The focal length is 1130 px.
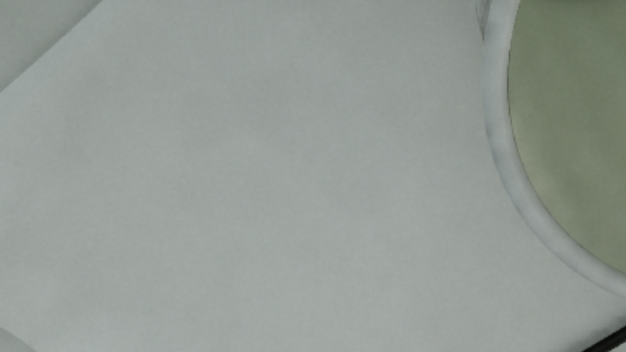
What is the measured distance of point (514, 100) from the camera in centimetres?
19.1

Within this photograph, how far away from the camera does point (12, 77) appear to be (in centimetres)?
26.6

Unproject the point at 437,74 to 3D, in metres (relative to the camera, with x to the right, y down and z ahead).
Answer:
(0.030, -0.024, 0.274)

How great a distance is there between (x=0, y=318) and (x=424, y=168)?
118mm

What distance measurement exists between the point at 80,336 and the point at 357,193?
0.278ft

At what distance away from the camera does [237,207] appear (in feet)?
0.942

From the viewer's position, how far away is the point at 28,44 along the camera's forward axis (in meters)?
0.263

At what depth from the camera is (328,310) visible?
0.305 metres

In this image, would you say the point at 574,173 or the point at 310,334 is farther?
the point at 310,334

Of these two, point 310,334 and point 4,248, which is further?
point 310,334

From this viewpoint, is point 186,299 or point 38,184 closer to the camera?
point 38,184

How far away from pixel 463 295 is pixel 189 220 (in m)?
0.077

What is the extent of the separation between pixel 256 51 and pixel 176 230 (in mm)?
53

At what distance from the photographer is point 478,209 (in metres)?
0.293

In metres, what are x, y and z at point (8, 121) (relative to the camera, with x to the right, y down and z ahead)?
(-0.074, -0.013, 0.270)

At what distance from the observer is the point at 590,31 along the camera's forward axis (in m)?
0.244

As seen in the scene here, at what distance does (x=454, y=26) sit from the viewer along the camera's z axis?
0.268 meters
